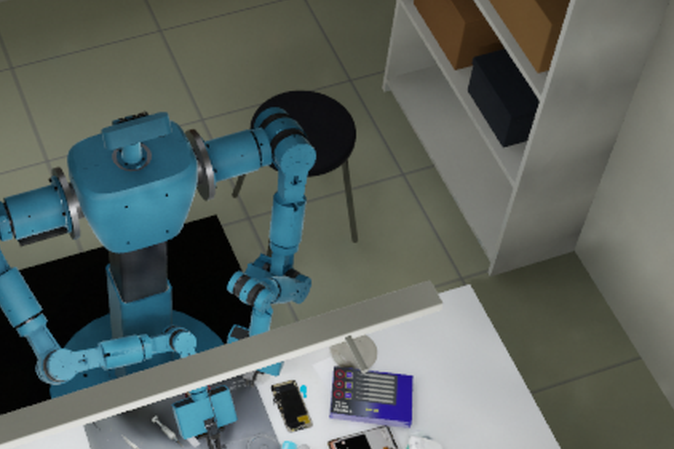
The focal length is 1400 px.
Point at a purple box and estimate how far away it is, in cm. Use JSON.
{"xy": [347, 403], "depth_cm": 354.9}
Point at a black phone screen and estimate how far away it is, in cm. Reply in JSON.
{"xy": [294, 400], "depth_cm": 358.6}
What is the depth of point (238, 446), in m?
3.510
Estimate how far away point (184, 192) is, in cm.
329.5
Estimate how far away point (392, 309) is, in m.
2.654
